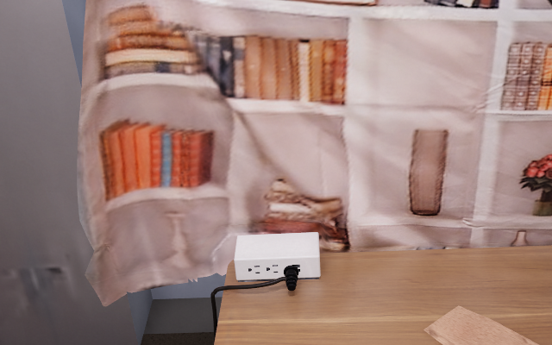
The distance of the white power outlet box at <283, 250> from the point at <531, 216> is about 0.4m.
The point at <100, 153> and the point at <398, 222> are 0.5m apart.
The estimated depth of the point at <531, 216> from the camera is 1.2m.
In camera coordinates, the white power outlet box at <283, 250> has a depth of 1.2m.
